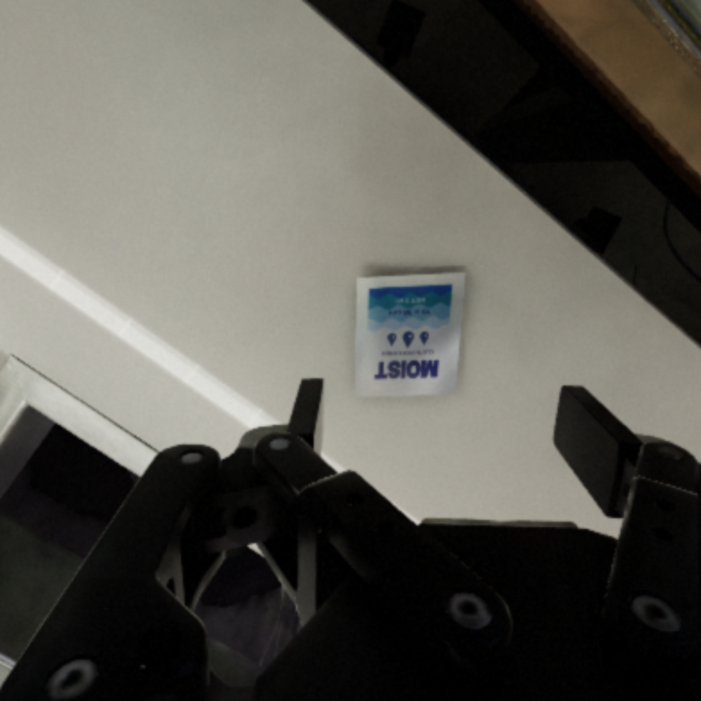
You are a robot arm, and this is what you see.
1. Tell me the distance from the viewpoint to the point at (479,24). (in inches) Just the number.
35.0
2. Work out whether the point at (235,248) or the point at (60,524) is the more distant one.
point at (60,524)
3. What's the distance from my viewpoint to the point at (468,31)? (in inches) Just the number.
35.2
4. Depth estimate for the point at (536,470), please. (in inches) Just the number.
9.6
5. How far would I have to move to get from the point at (479,24) to the point at (60,524) in a straight line? (in inches) Just the number.
42.3
6. In this picture, how far from the camera is the point at (644,454)? (in inches) Just the number.
4.5
7. What distance is the point at (379,354) from the camera at? (in inches) Just the number.
8.6
